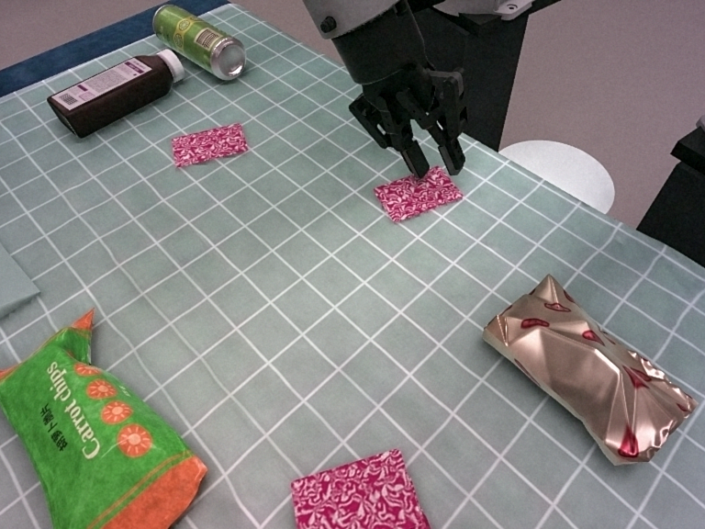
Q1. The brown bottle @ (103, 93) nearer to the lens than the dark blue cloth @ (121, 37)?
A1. yes

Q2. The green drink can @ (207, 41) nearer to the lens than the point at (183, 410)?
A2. no

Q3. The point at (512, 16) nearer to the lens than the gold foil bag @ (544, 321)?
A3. no

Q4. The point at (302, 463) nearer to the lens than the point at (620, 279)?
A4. yes

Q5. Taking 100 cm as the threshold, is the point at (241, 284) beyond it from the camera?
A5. no

